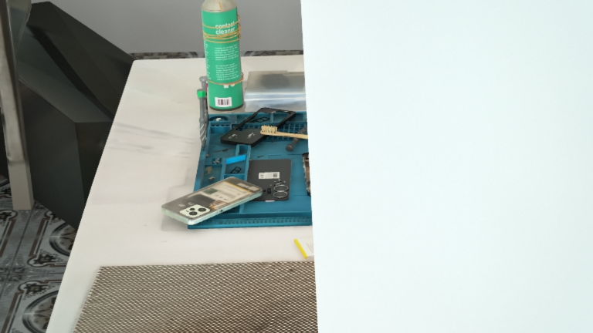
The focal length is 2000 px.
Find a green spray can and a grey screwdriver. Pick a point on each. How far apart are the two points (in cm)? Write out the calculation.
Green spray can: at (218, 34), depth: about 355.2 cm
Grey screwdriver: at (202, 122), depth: about 339.7 cm
Offset across the image: about 16.1 cm
Depth offset = 355.2 - 339.7 = 15.5 cm
Total distance = sqrt(offset across the image^2 + depth offset^2) = sqrt(16.1^2 + 15.5^2) = 22.3 cm
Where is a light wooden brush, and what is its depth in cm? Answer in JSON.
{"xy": [269, 129], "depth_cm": 347.4}
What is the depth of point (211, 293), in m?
2.97
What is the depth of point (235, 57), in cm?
358.0
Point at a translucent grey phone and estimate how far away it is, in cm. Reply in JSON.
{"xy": [194, 211], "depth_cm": 317.0}
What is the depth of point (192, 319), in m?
2.90
